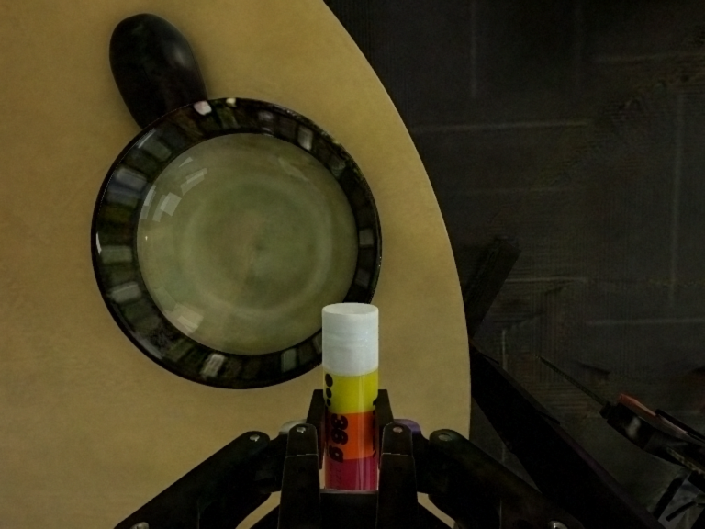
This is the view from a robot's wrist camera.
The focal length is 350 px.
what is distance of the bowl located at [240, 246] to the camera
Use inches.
It's 11.4 in away.
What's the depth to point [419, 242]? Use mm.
It's roughly 292 mm from the lens.
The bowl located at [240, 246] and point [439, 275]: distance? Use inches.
They're about 6.7 in apart.
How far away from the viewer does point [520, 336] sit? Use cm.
That's 102.9 cm.
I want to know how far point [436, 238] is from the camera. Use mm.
The depth is 291 mm.
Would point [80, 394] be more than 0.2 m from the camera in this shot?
yep
